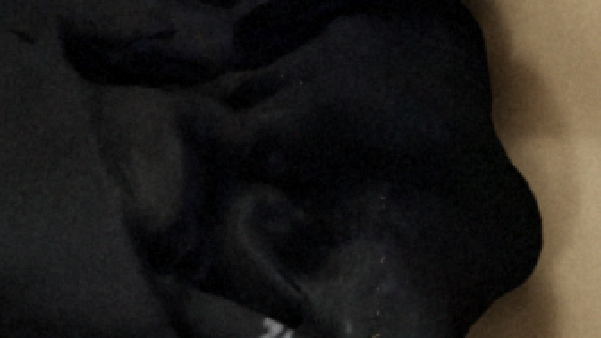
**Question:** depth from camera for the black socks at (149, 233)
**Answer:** Approximately 37.5 inches.

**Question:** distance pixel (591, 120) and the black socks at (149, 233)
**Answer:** Just about 4.2 inches.

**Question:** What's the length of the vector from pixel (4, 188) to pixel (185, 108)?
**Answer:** roughly 1.5 inches

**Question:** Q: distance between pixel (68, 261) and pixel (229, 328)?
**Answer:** Around 1.3 inches.

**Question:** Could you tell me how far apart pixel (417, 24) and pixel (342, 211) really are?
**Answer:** Around 1.6 inches, point to point.

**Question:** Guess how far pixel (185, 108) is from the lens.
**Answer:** 38.0 inches from the camera.

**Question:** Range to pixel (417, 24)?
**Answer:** Maybe 39.1 inches.

